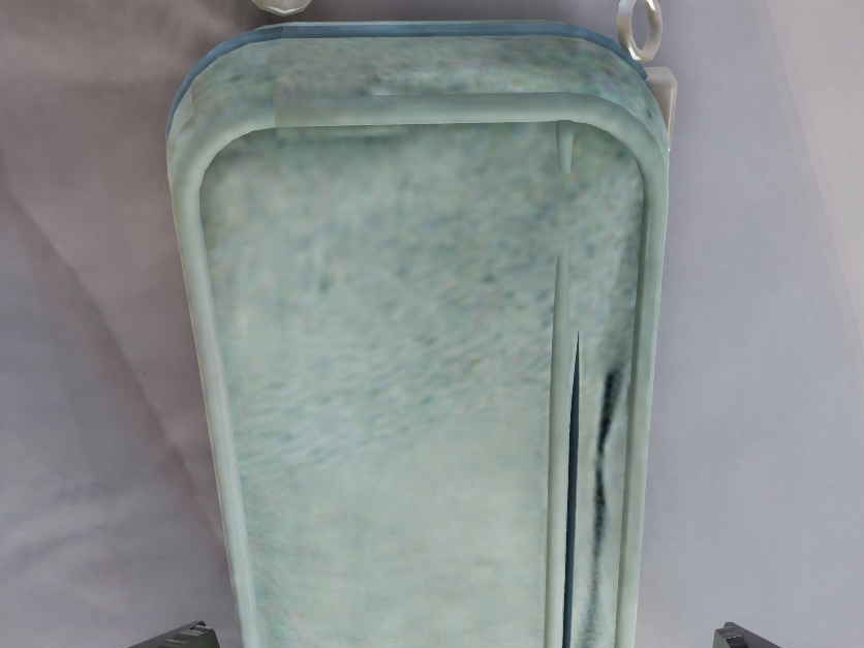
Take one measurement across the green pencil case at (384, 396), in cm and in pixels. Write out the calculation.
True span ≈ 6.4 cm
Opposite edges: (203, 396), (652, 396)
Span in the image = 652 - 203 = 449 px
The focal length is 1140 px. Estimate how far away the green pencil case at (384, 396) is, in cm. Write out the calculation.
Depth = focal length × true span / span in the image = 1140 × 6.4 / 449 = 16.2 cm
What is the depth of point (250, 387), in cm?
16.0
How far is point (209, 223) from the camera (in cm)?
14.7
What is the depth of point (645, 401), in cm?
16.6
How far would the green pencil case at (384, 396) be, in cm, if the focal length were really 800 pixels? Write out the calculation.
Depth = focal length × true span / span in the image = 800 × 6.4 / 449 = 11.4 cm
